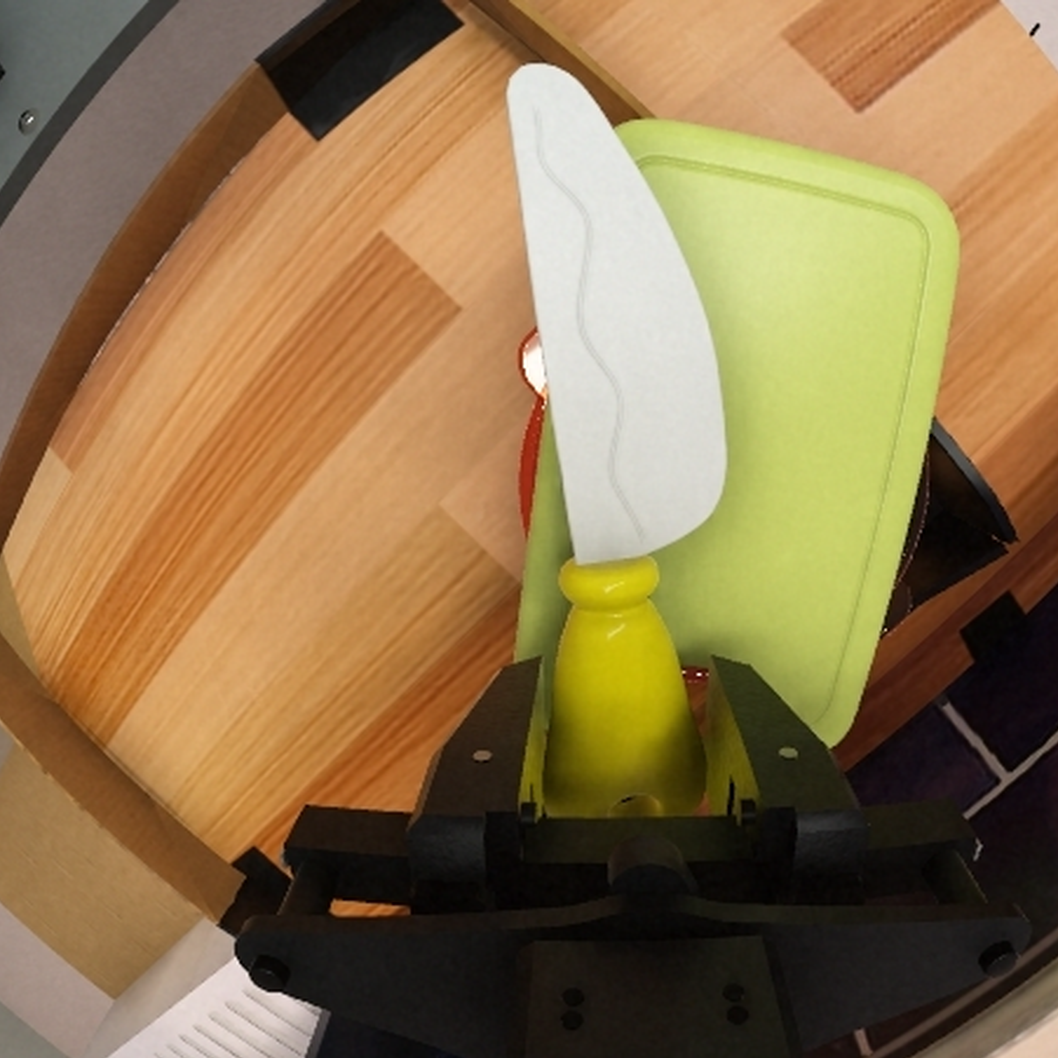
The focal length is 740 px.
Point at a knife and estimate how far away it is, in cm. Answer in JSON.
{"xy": [636, 308], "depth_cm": 11.0}
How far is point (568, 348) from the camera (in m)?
0.11
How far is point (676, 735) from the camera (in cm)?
12.8
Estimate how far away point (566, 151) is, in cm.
10.1
